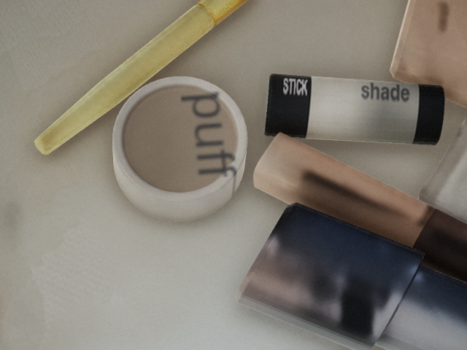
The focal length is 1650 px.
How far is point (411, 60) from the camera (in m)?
0.591
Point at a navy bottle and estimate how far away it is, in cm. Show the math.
Position in the image: (355, 270)
Edges: (260, 250), (399, 305)
Span in pixels = sqrt((399 - 260)^2 + (305 - 250)^2) = 149 px
Actual span: about 4.9 cm
Distance from the camera = focal length * actual span / span in pixels = 1650 * 4.9 / 149 = 54.3 cm
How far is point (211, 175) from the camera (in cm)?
56.9
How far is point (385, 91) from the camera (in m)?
0.579
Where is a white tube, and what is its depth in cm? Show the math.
Position in the image: (335, 102)
Edges: (309, 107), (443, 117)
Span in pixels = sqrt((443 - 309)^2 + (117 - 107)^2) = 134 px
Actual span: about 4.7 cm
Distance from the camera = focal length * actual span / span in pixels = 1650 * 4.7 / 134 = 57.9 cm
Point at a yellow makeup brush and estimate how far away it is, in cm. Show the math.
Position in the image: (85, 110)
Edges: (129, 57), (147, 80)
Span in pixels = sqrt((147 - 129)^2 + (80 - 57)^2) = 29 px
Actual span: about 1.0 cm
Distance from the camera = focal length * actual span / span in pixels = 1650 * 1.0 / 29 = 56.9 cm
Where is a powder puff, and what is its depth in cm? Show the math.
Position in the image: (175, 155)
Edges: (179, 76), (179, 220)
Span in pixels = 220 - 76 = 144 px
Actual span: about 5.1 cm
Distance from the camera = focal length * actual span / span in pixels = 1650 * 5.1 / 144 = 58.4 cm
